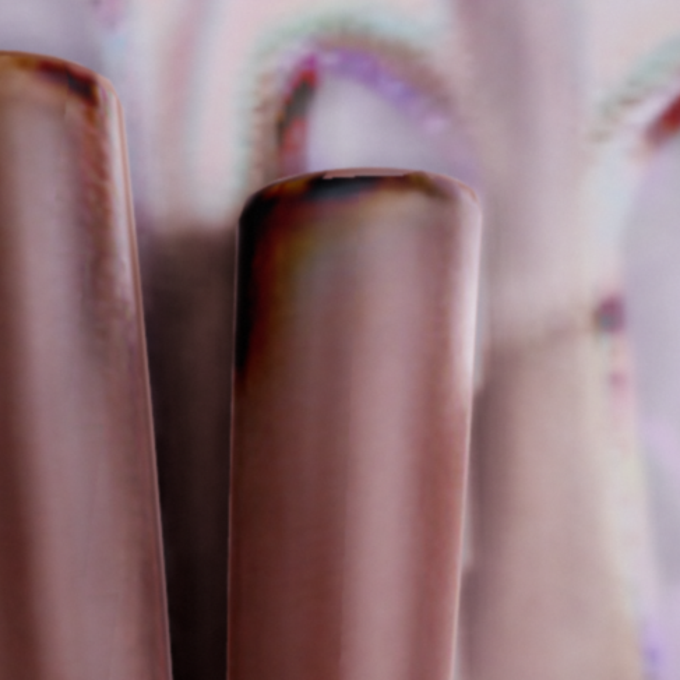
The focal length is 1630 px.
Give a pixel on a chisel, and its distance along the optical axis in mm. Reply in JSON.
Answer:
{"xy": [333, 584], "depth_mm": 126}

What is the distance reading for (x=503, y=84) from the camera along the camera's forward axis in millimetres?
142

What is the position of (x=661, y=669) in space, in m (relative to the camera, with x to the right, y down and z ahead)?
(0.028, 0.028, 0.140)

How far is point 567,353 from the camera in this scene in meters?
0.141

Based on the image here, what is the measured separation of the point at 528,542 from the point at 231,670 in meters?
0.030

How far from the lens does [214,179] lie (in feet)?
0.473

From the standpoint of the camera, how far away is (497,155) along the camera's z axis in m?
0.142

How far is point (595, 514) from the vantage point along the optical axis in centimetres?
14.1

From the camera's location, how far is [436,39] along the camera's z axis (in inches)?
5.68

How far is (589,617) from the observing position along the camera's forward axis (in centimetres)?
14.1

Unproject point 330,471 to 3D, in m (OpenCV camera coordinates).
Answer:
(-0.001, 0.010, 0.125)

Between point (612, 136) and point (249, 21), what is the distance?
0.109 ft

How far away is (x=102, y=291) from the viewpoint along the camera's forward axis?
13.2cm
